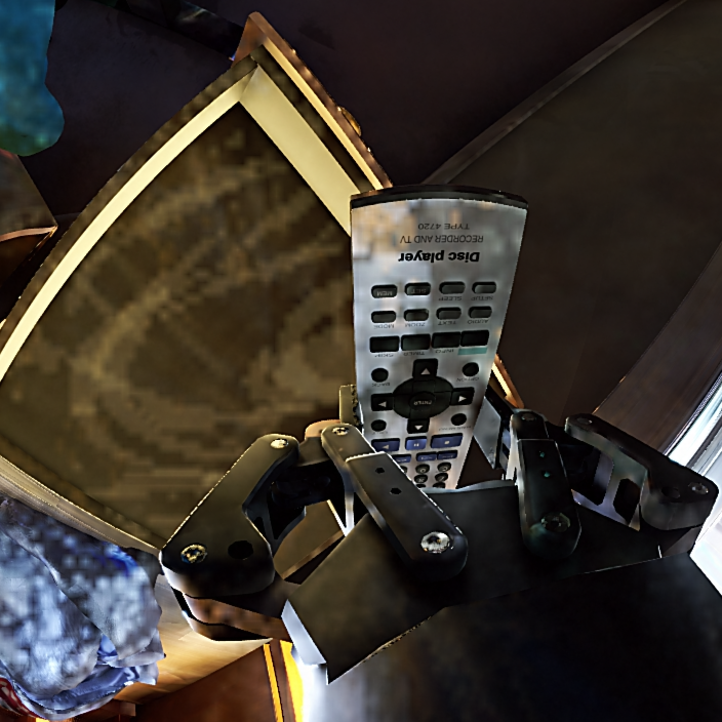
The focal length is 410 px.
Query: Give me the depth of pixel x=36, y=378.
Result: 29.6 centimeters
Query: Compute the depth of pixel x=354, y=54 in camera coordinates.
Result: 76.3 centimeters
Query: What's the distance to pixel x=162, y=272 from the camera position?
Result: 30.6 centimeters
